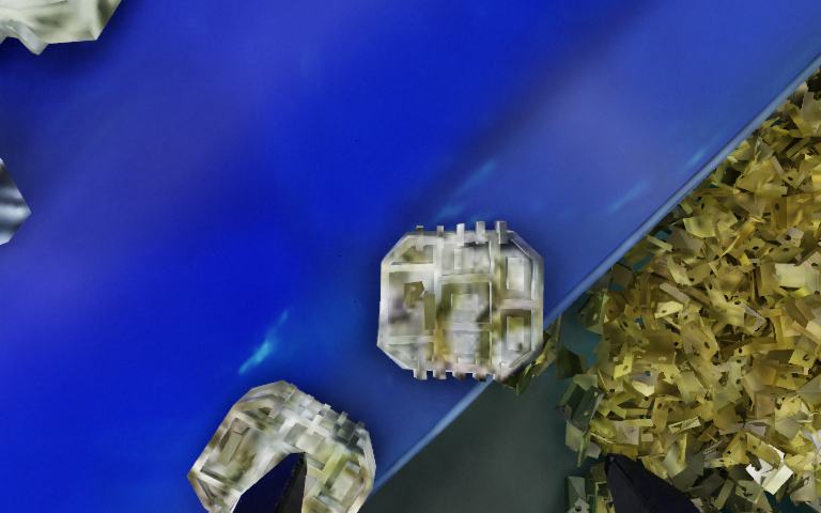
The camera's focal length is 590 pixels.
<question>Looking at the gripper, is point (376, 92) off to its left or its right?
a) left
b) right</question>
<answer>a</answer>
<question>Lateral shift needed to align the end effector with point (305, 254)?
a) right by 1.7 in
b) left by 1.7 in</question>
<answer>b</answer>
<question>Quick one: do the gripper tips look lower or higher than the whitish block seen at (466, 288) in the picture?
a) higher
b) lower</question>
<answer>b</answer>
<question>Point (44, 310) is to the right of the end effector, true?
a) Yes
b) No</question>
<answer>b</answer>
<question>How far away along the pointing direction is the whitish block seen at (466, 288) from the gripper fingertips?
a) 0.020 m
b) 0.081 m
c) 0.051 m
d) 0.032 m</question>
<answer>c</answer>
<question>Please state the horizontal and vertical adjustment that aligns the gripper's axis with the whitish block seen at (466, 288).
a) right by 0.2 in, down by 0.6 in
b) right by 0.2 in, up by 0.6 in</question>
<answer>b</answer>
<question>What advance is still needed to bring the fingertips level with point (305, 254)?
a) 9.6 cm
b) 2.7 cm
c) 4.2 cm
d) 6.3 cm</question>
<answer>d</answer>
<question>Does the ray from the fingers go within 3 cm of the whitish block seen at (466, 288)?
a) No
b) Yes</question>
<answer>b</answer>
